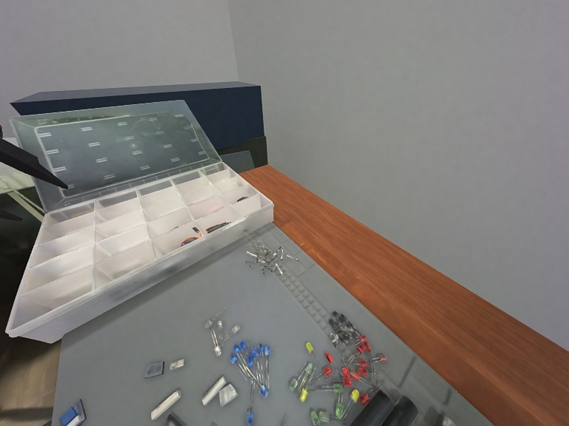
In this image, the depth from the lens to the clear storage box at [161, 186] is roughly 383mm.
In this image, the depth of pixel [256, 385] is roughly 165mm.
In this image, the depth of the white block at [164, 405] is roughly 153mm.
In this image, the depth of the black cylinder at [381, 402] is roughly 150mm.
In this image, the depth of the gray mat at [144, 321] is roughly 209mm.
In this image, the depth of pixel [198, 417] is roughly 153mm.
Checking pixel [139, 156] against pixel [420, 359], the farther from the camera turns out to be pixel [139, 156].
